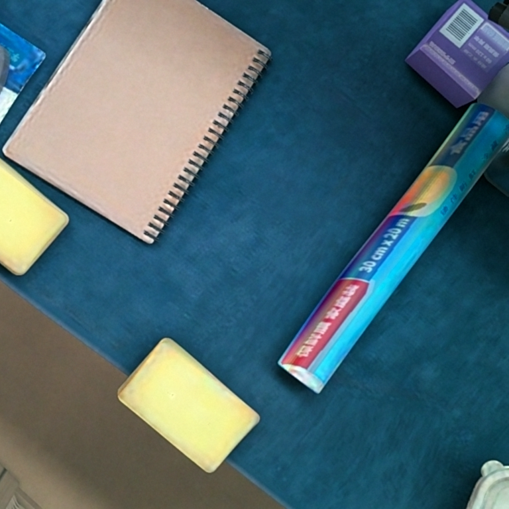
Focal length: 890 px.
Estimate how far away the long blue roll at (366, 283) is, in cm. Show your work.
Real size ~ 29.6 cm
Edge pixels: (296, 378), (496, 110)
Size in the image = sqrt((496 - 296)**2 + (378 - 110)**2) = 334 px
Depth = focal length * real size / size in the image = 890 * 29.6 / 334 = 78.9 cm
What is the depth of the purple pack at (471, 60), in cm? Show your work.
Real size ~ 7.0 cm
Edge pixels: (433, 27), (492, 79)
Size in the image = sqrt((492 - 433)**2 + (79 - 27)**2) = 79 px
Depth = focal length * real size / size in the image = 890 * 7.0 / 79 = 78.9 cm
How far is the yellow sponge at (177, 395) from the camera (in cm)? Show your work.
Real size ~ 11.2 cm
Edge pixels: (140, 363), (234, 446)
Size in the image = sqrt((234 - 140)**2 + (446 - 363)**2) = 125 px
Depth = focal length * real size / size in the image = 890 * 11.2 / 125 = 79.7 cm
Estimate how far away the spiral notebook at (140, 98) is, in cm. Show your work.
Real size ~ 21.1 cm
Edge pixels: (77, 200), (200, 4)
Size in the image = sqrt((200 - 77)**2 + (200 - 4)**2) = 231 px
Depth = focal length * real size / size in the image = 890 * 21.1 / 231 = 81.3 cm
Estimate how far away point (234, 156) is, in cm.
82.3
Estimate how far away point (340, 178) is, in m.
0.83
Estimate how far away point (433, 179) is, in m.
0.79
